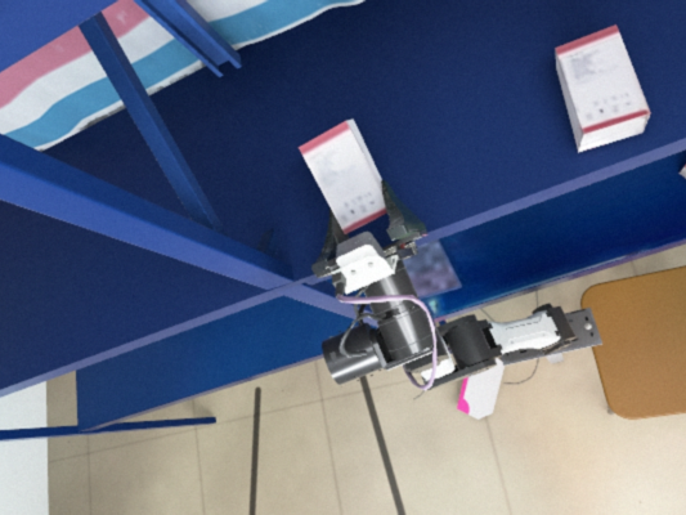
Which object lies further away from the lens, the white box at [330, 152] or the stool at [664, 331]? The stool is farther.
What's the range from the camera to the surface at [180, 399] in cm? Roughly is fine. That's 156cm.
What's the as-the-crow-flies distance from the surface at [590, 281] to the white box at [330, 152] in cm? Roughly is fine. I'd say 149cm.
Guess how far the surface at [252, 183] is from the lens. Measure in cm. Roughly is fine. 85cm or so.
What's the distance from my viewpoint to the surface at [341, 443] in cm? Roughly is fine. The surface at [341, 443] sits about 208cm away.
which is nearer, the surface at [475, 201] or the surface at [111, 354] Should be the surface at [475, 201].
